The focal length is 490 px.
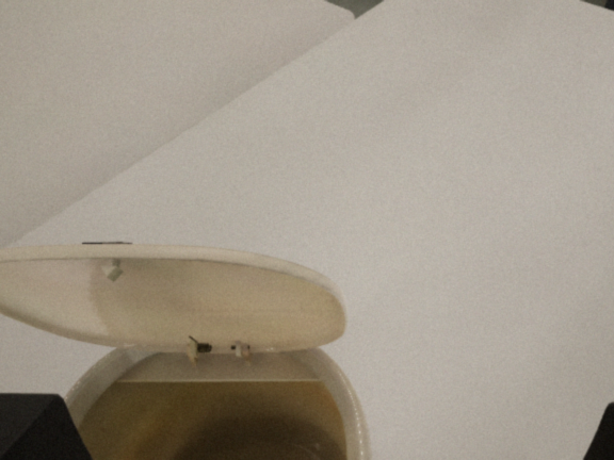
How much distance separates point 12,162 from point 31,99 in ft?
0.349

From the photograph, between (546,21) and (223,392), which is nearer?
(223,392)

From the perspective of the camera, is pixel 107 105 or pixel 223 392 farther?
pixel 107 105

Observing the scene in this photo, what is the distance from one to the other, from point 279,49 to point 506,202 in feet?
1.131

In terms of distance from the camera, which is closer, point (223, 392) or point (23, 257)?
point (23, 257)

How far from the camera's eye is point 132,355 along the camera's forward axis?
222 millimetres

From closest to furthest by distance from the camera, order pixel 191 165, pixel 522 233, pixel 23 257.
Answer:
pixel 23 257 < pixel 522 233 < pixel 191 165

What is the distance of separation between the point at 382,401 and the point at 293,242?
0.504ft

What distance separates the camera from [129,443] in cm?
26.5

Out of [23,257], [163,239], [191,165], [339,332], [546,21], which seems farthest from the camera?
[546,21]

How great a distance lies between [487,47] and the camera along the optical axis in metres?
0.584

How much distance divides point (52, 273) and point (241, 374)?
4.10 inches

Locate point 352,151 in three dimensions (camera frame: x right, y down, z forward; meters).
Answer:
(0.046, -0.078, 0.487)

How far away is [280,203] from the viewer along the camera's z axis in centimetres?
45.1

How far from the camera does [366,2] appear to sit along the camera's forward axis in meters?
1.187

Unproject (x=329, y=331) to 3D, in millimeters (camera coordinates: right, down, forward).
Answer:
(9, 40, 192)

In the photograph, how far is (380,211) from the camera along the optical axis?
43.7cm

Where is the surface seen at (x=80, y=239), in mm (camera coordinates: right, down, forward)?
(-198, 8, 443)

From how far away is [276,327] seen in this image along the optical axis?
0.191 meters

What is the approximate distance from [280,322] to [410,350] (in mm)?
197

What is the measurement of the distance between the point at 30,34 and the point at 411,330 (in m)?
0.641

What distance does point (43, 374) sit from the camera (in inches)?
14.41

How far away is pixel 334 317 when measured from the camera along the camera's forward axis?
173 millimetres
